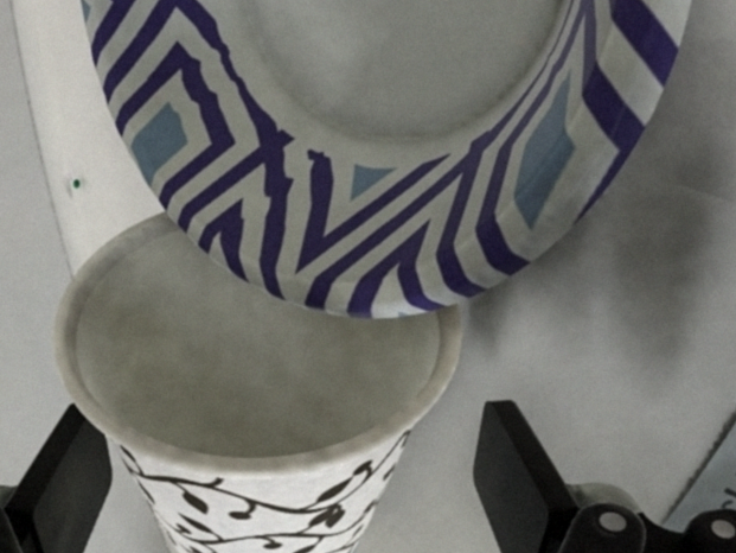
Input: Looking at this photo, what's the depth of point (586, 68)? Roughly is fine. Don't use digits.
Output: seven centimetres
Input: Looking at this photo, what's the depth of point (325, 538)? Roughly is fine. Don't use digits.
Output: thirteen centimetres
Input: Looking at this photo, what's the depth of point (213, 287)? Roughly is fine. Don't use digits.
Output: sixteen centimetres
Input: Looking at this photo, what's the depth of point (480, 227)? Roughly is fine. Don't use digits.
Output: eight centimetres
